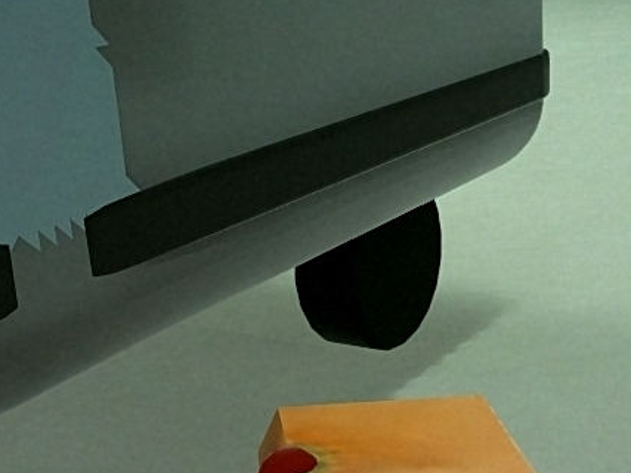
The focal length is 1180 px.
the point at (204, 46) distance from lens: 47.2 centimetres
extra depth of the point at (356, 287) over the point at (380, 169): 11.7 centimetres
the point at (291, 152) camera range: 52.5 centimetres
viewer distance to the point at (126, 223): 44.0 centimetres
the point at (223, 277) distance to camera: 50.4 centimetres
the point at (361, 260) range from camera: 71.3 centimetres
